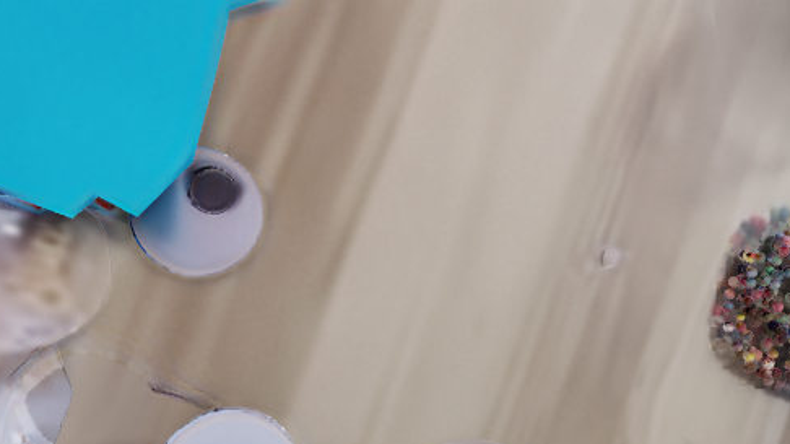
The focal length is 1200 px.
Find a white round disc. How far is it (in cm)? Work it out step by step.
Position in the image: (215, 239)
Edges: (157, 264), (250, 174)
Size in the image = √((250 − 157)² + (264 − 174)²) = 129 px
Actual size ≈ 5.7 cm
Distance = focal length × actual size ÷ size in the image = 1200 × 5.7 ÷ 129 = 53.0 cm
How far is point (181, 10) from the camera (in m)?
0.528
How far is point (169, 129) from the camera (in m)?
0.525
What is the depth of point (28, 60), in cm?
50.4
